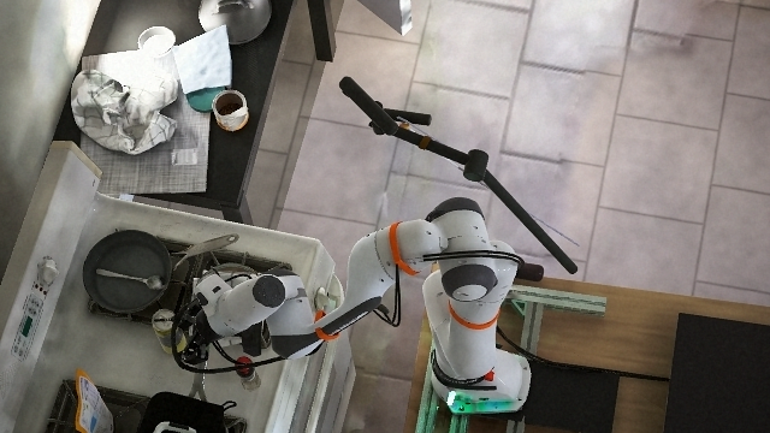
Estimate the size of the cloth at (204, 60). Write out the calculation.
True size ~ 13.9 cm
Endpoints: (177, 65), (230, 56)
Size in pixels = sqrt((230 - 177)**2 + (65 - 56)**2) = 54 px
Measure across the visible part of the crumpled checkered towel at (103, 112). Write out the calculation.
True size ~ 22.0 cm
Endpoints: (73, 113), (159, 111)
Size in pixels = sqrt((159 - 73)**2 + (113 - 111)**2) = 86 px
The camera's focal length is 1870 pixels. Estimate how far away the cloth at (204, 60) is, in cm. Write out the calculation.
Depth = focal length * true size / size in pixels = 1870 * 13.9 / 54 = 481.4 cm
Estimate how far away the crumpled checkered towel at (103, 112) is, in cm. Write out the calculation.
Depth = focal length * true size / size in pixels = 1870 * 22.0 / 86 = 478.4 cm
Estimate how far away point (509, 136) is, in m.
5.480
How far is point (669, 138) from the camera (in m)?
5.445
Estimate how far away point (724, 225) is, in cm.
531.8
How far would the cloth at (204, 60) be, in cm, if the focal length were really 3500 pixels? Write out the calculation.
Depth = focal length * true size / size in pixels = 3500 * 13.9 / 54 = 900.9 cm
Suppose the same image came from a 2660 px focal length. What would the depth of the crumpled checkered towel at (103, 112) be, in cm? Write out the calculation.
Depth = focal length * true size / size in pixels = 2660 * 22.0 / 86 = 680.5 cm
